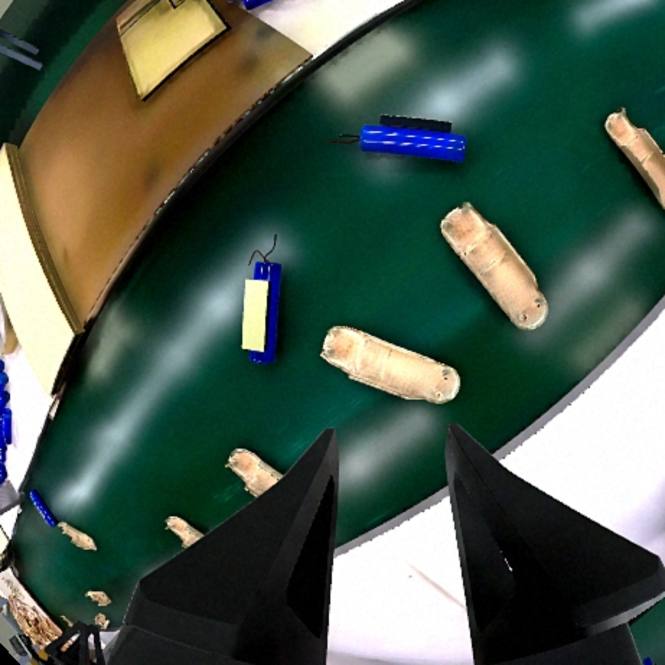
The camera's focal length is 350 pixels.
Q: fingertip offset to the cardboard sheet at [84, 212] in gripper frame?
10.9 inches left, 2.9 inches up, 6.7 inches forward
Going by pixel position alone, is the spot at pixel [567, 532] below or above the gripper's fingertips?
below
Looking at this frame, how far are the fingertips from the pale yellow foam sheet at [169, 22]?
around 15.2 inches
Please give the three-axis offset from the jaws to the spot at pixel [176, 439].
7.2 inches left, 4.9 inches down, 4.3 inches forward
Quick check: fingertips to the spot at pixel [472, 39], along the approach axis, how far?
around 7.5 inches
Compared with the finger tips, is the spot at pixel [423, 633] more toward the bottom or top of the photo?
bottom
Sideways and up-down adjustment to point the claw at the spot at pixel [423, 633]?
1.5 inches right, 12.1 inches down
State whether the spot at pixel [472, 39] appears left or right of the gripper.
right
